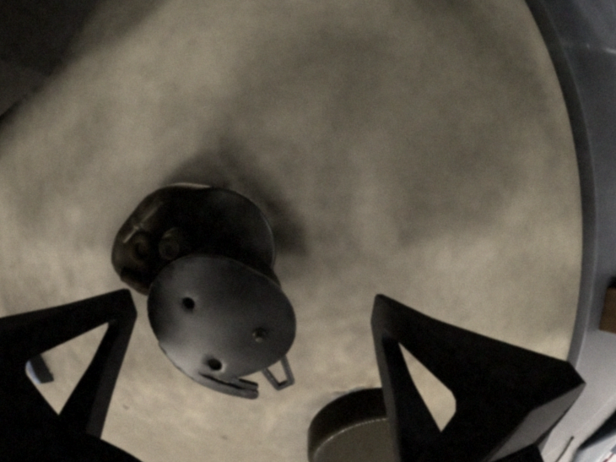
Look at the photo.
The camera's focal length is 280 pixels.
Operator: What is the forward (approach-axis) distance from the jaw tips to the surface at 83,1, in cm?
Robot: 0.7 cm.
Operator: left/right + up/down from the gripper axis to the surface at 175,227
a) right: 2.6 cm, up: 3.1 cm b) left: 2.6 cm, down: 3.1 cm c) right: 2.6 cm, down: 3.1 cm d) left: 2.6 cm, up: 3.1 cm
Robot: d
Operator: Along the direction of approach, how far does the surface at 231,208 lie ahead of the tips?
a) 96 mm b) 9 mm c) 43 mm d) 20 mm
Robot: b
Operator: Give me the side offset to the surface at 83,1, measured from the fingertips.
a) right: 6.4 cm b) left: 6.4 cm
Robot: b
